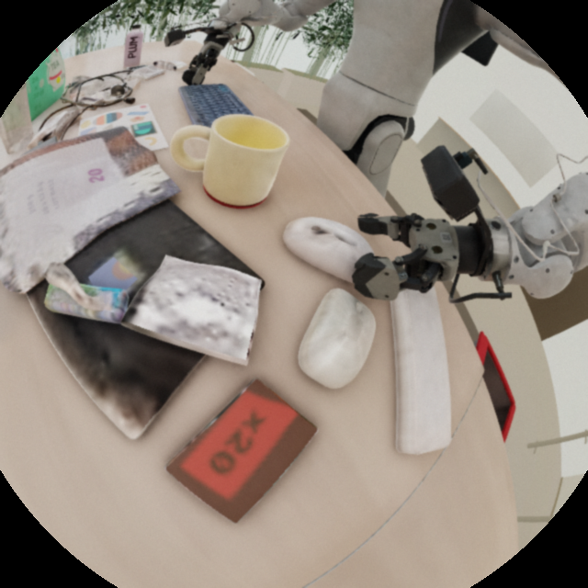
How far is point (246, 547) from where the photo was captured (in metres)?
0.120

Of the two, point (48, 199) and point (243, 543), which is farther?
point (48, 199)

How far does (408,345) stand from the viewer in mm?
248

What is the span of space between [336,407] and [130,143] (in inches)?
17.21

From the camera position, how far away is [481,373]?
1.089 ft

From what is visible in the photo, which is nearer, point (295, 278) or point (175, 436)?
point (175, 436)

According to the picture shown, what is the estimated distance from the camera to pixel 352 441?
0.666ft

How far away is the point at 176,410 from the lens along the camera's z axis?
0.162 metres

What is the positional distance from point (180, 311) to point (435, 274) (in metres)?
0.237

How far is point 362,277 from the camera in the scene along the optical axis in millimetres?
239

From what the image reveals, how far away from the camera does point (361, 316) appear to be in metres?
0.229

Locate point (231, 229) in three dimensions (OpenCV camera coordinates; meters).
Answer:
(-0.071, -0.075, 0.258)

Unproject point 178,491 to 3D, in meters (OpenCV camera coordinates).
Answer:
(-0.095, 0.163, 0.130)

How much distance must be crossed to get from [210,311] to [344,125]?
546mm

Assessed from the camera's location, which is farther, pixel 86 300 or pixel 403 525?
pixel 403 525

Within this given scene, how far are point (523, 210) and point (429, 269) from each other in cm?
17.2

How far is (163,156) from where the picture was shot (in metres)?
0.270
